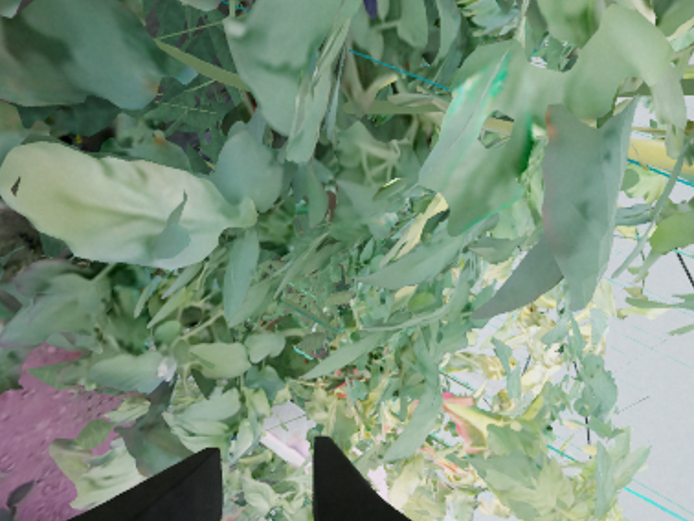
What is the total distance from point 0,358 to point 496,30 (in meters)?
0.836

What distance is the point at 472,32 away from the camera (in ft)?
1.709

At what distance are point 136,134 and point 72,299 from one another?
8.09 inches

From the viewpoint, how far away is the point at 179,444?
491 millimetres

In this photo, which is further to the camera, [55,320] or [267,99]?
[55,320]

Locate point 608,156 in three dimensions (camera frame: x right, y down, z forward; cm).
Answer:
(10.8, -4.2, 17.6)

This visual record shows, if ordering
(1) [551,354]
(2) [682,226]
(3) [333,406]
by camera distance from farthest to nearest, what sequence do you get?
1. (1) [551,354]
2. (3) [333,406]
3. (2) [682,226]

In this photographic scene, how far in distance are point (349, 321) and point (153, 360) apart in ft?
0.888

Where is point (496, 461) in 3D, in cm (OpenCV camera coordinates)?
(13.7, 18.6, 36.5)

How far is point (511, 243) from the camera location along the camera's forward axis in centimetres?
39.9

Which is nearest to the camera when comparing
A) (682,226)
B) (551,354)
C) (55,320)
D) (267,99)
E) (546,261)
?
(546,261)

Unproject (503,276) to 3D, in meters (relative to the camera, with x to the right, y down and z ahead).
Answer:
(0.354, 0.039, 0.934)

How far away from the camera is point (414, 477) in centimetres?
51.2

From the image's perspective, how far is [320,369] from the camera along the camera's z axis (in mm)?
431

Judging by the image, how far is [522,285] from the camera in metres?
0.191

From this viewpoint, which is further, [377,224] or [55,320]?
[55,320]

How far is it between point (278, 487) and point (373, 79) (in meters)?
0.960

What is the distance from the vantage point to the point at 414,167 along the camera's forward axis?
0.412 m

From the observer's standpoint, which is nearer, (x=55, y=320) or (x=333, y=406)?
(x=55, y=320)

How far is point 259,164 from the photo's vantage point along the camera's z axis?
274 millimetres

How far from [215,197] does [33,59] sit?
208mm

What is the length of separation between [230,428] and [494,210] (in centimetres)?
43.3

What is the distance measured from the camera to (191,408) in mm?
460
